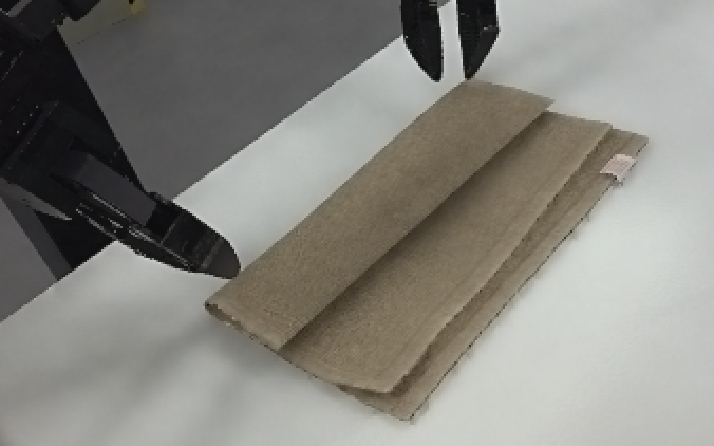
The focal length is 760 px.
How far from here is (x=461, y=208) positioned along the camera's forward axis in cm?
60.4

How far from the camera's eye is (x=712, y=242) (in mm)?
509

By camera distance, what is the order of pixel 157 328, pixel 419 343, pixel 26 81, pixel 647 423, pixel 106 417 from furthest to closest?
pixel 157 328
pixel 106 417
pixel 419 343
pixel 26 81
pixel 647 423

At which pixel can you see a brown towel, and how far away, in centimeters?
(412, 210), 58.9 centimeters

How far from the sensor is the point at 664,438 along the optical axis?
41.0 centimetres

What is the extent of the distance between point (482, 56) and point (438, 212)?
170 millimetres

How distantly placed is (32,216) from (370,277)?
729 mm

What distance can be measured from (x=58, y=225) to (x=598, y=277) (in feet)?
2.742

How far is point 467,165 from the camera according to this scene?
61.7 centimetres

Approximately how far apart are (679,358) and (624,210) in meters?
0.145

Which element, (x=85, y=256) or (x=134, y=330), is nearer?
(x=134, y=330)

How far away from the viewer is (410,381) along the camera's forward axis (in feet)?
1.599

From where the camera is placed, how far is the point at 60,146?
0.456 meters

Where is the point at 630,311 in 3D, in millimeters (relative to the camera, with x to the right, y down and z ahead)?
(178, 58, 484)

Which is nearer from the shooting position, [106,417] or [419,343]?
[419,343]

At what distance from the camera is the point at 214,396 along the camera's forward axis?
53.2cm

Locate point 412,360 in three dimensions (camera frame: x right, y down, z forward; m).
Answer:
(0.037, 0.088, 0.493)

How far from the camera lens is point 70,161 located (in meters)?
0.464
